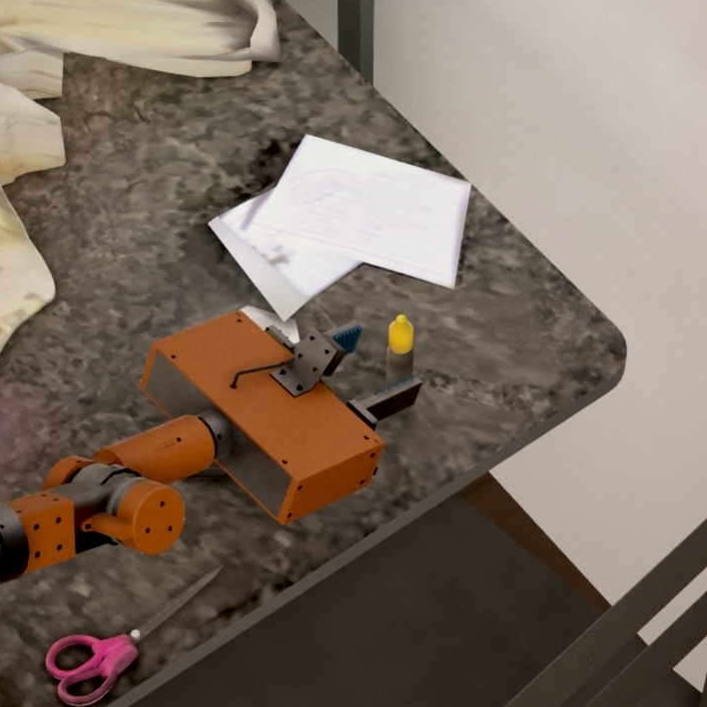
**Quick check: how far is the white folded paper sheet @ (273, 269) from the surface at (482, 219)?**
0.18 meters

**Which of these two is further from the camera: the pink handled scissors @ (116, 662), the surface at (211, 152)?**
the surface at (211, 152)

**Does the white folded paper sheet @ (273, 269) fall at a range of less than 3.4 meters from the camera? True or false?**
true

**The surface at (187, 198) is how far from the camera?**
2.13 meters

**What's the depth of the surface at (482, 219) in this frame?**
2.11 meters

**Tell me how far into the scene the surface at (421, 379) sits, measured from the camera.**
2.02 meters

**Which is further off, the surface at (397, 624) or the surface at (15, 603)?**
the surface at (397, 624)

